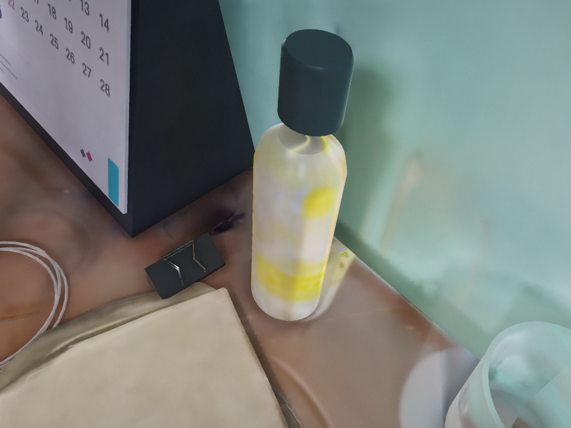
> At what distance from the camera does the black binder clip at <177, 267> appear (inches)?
8.9
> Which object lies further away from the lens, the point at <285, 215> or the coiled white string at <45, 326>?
coiled white string at <45, 326>
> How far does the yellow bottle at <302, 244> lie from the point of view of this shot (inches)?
7.0
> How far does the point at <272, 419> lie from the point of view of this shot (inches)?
7.4
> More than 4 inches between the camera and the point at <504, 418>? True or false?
True.
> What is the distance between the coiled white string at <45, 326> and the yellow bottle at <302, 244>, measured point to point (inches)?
4.7
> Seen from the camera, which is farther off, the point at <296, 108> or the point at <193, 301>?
point at <193, 301>
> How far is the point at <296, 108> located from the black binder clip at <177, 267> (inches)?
4.4
